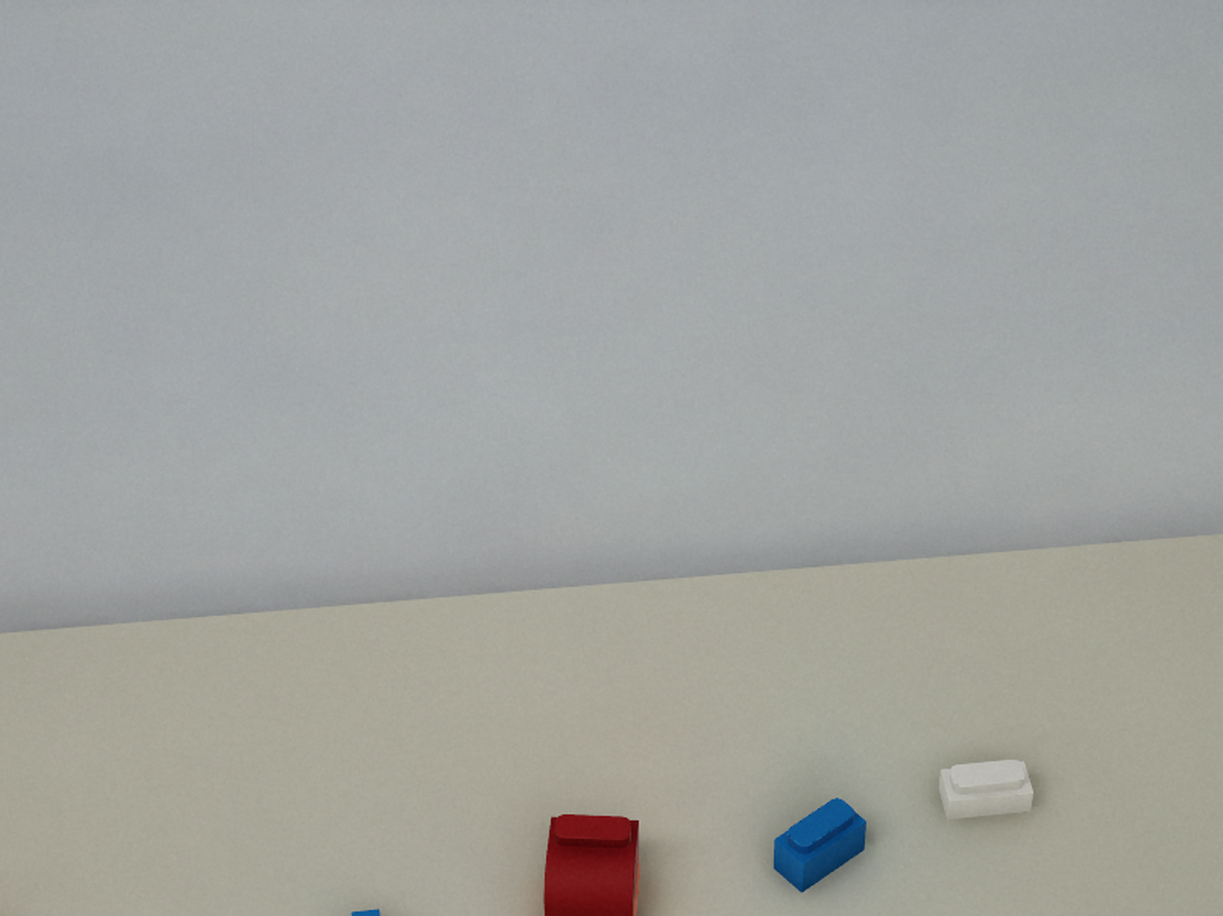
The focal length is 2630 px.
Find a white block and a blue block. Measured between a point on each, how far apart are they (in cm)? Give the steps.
White block: pixel (982, 790), depth ≈ 95.8 cm
Blue block: pixel (801, 842), depth ≈ 92.7 cm
Difference in the image plane ≈ 6.8 cm
Depth difference = 95.8 − 92.7 = 3.1 cm
Total distance = √(difference in the image plane² + depth difference²) = √(6.8² + 3.1²) = 7.5 cm
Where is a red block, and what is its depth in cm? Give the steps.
Location: (589, 848)
Edges: (544, 875), (638, 879)
Span in pixels = √((638 − 544)² + (879 − 875)²) = 94 px
Actual span ≈ 3.3 cm
Depth = focal length × actual span ÷ span in pixels = 2630 × 3.3 ÷ 94 = 92.3 cm
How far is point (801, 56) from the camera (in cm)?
89.9
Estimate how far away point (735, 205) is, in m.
0.939
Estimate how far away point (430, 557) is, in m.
1.040
